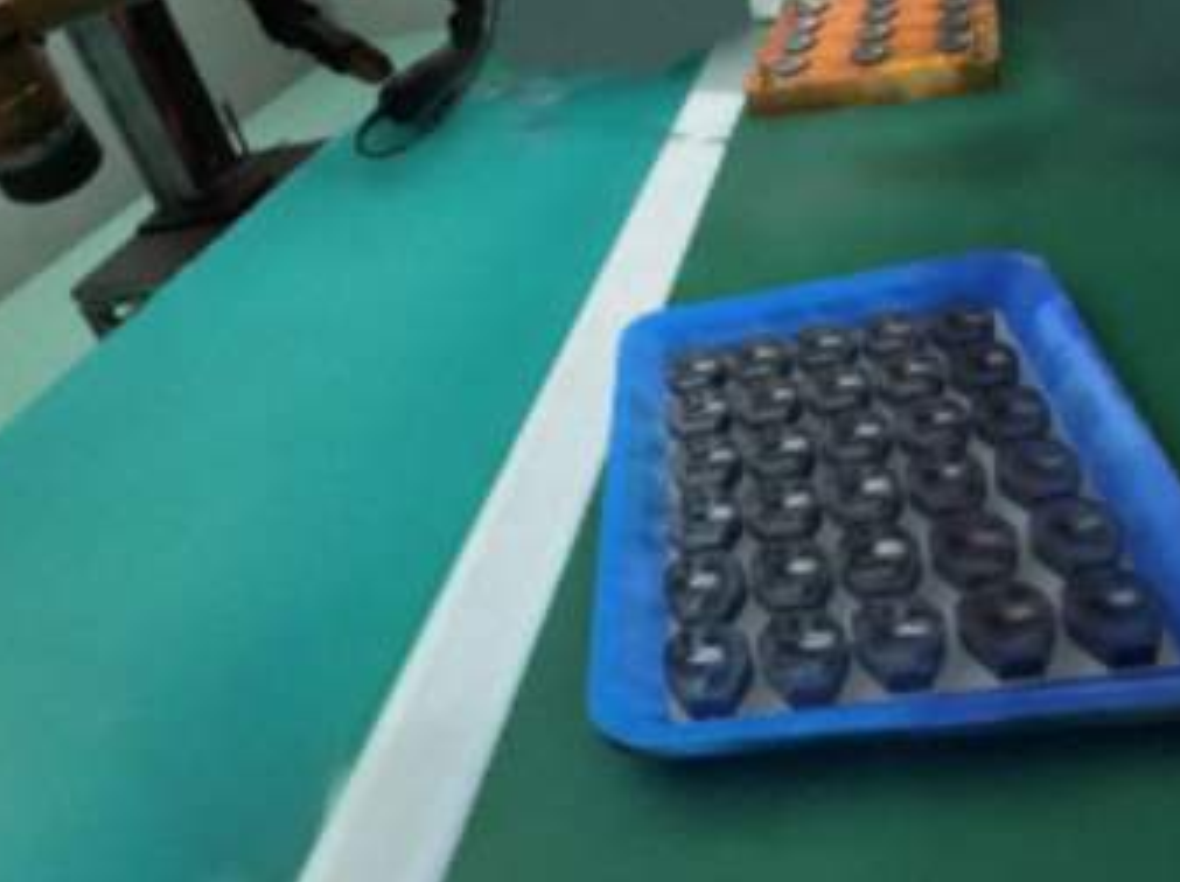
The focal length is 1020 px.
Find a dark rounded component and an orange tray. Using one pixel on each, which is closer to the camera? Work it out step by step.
Dark rounded component: at (915, 652), depth ≈ 26.9 cm
Orange tray: at (894, 78), depth ≈ 60.2 cm
Comparison: 26.9 < 60.2
Closer: dark rounded component
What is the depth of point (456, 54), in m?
0.85
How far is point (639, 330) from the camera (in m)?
0.42
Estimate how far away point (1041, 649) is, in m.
0.26
